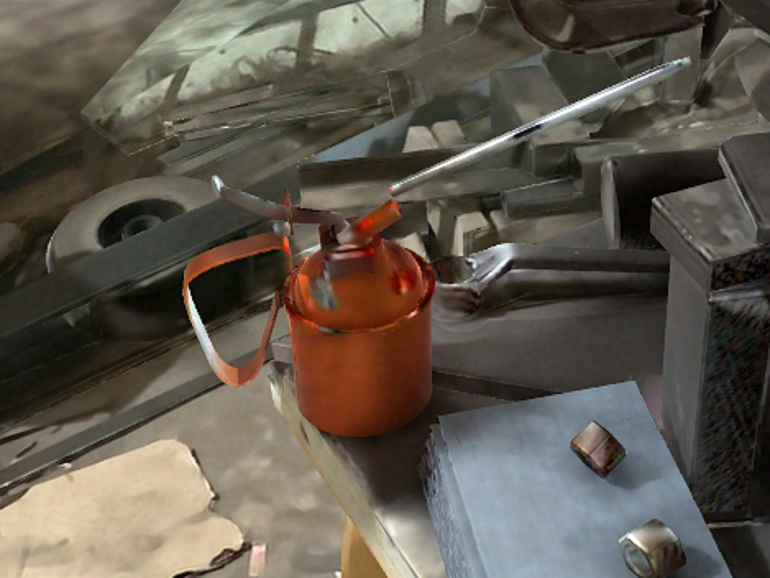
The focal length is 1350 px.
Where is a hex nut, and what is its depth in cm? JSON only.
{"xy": [608, 449], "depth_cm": 56.7}
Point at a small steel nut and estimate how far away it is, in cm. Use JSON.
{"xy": [649, 544], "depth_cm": 52.5}
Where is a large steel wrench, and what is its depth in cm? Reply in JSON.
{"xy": [485, 270], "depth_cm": 71.7}
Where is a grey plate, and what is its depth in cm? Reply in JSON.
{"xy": [465, 527], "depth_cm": 57.7}
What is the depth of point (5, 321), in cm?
182.1
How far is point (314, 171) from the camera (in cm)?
174.3
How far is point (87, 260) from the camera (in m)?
1.894
